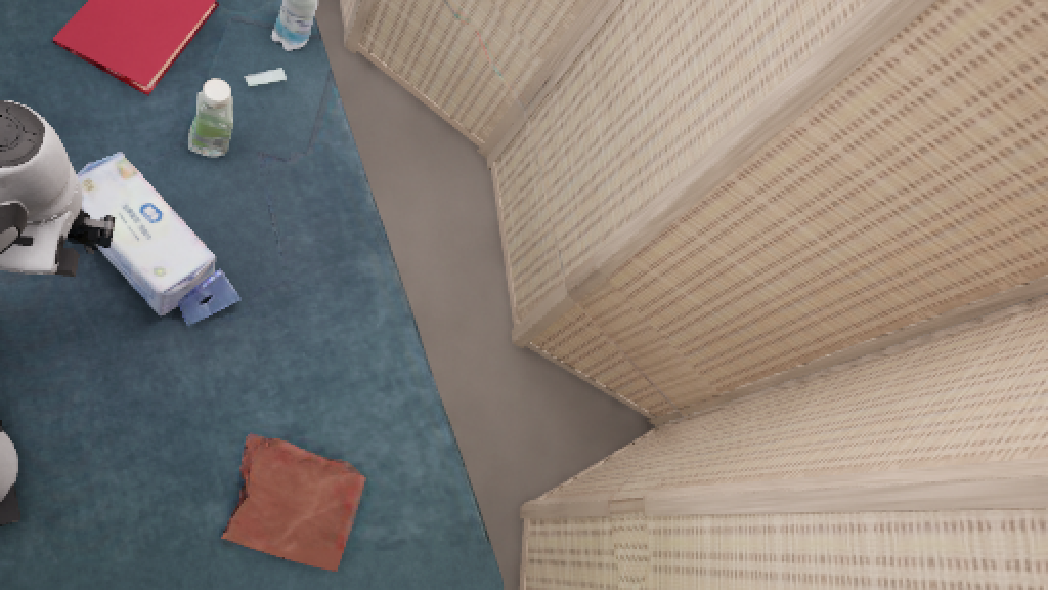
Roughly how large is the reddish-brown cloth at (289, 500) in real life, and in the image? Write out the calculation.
True span ~ 17.3 cm
Edge pixels: (241, 487), (354, 519)
Span in pixels = sqrt((354 - 241)**2 + (519 - 487)**2) = 117 px
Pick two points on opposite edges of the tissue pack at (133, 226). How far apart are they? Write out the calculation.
True span ~ 27.0 cm
Edge pixels: (83, 170), (212, 314)
Span in pixels = sqrt((212 - 83)**2 + (314 - 170)**2) = 193 px
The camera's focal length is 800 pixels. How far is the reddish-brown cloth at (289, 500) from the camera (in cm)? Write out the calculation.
Distance from the camera = focal length * true span / span in pixels = 800 * 17.3 / 117 = 118.3 cm
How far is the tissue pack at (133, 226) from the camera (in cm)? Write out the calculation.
Distance from the camera = focal length * true span / span in pixels = 800 * 27.0 / 193 = 111.9 cm
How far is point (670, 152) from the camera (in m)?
1.482
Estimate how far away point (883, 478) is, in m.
1.042
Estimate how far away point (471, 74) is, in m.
2.115
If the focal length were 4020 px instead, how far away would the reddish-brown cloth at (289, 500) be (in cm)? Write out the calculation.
Distance from the camera = focal length * true span / span in pixels = 4020 * 17.3 / 117 = 594.4 cm
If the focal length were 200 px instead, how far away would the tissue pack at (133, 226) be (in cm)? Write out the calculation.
Distance from the camera = focal length * true span / span in pixels = 200 * 27.0 / 193 = 28.0 cm
